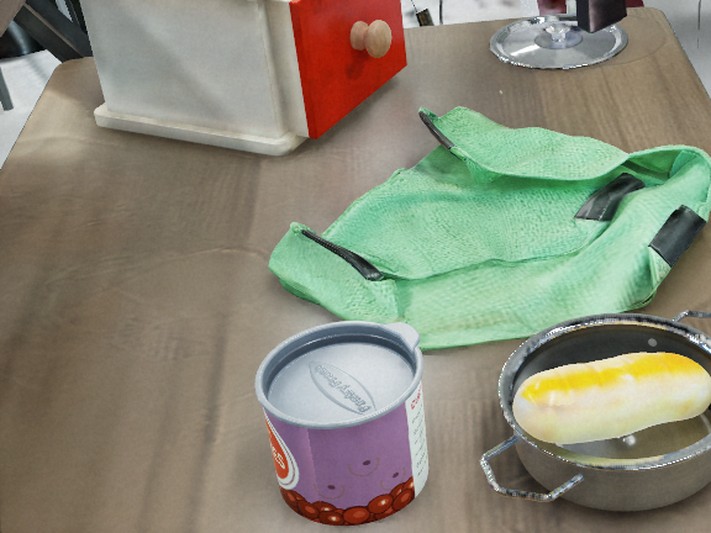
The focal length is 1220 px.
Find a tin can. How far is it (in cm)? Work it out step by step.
Pixel: (332, 381)
Endpoints: (336, 322), (346, 525)
Size in the image = √((346 − 336)² + (525 − 322)²) = 203 px
True size ≈ 8.2 cm
Depth = focal length × true size ÷ size in the image = 1220 × 8.2 ÷ 203 = 49.3 cm
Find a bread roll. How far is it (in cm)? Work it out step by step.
Pixel: (630, 381)
Endpoints: (606, 359), (620, 436)
Size in the image = √((620 − 606)² + (436 − 359)²) = 78 px
True size ≈ 3.1 cm
Depth = focal length × true size ÷ size in the image = 1220 × 3.1 ÷ 78 = 48.5 cm
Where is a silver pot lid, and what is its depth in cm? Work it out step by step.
Pixel: (537, 36)
Endpoints: (490, 41), (628, 41)
Size in the image = 628 − 490 = 138 px
True size ≈ 9.7 cm
Depth = focal length × true size ÷ size in the image = 1220 × 9.7 ÷ 138 = 85.8 cm
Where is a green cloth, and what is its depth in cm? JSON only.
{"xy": [617, 220], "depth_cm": 63.4}
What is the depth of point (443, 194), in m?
0.68
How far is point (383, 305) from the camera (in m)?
0.59
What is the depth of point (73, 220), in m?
0.70
